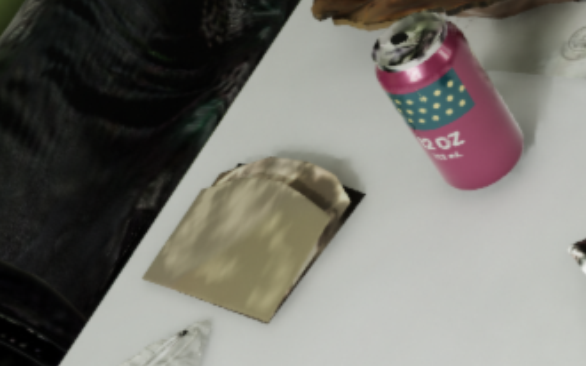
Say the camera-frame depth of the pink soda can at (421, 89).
89.5 cm
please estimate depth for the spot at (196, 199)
112.0 cm
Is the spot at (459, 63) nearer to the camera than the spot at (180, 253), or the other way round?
The spot at (459, 63)
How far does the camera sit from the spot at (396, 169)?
102.6 cm
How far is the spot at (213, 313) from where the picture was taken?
102.2 cm
